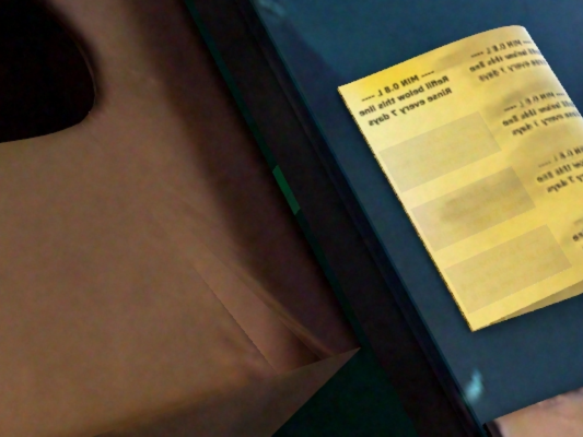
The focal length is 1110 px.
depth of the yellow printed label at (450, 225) About 565 millimetres.
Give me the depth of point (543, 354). About 558 millimetres.
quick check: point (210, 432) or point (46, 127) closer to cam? Point (210, 432).
